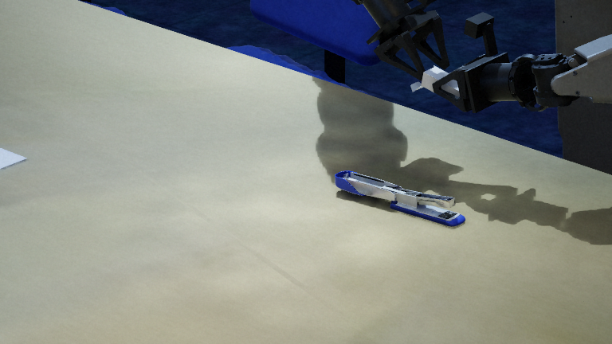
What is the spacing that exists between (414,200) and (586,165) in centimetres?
55.4

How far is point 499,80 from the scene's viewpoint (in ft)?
11.542

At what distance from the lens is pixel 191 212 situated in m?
3.592

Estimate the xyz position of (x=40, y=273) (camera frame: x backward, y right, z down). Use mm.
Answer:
(-3419, -383, 147)

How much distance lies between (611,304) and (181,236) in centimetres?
67.7

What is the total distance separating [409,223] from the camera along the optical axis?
350.1cm

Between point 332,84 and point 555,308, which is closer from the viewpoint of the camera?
point 555,308

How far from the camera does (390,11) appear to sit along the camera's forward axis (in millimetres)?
3658

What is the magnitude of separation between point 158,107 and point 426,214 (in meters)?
0.688

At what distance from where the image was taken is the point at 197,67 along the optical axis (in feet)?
13.761

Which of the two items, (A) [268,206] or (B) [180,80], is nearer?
(A) [268,206]

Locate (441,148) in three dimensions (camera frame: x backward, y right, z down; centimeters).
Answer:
(-376.6, 21.6, -3.7)

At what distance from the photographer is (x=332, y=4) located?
481.7cm

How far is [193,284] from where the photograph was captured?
3350 millimetres

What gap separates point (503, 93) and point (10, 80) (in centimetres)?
105.9

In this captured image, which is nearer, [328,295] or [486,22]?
[328,295]

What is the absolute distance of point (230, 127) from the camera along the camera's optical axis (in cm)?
390.9
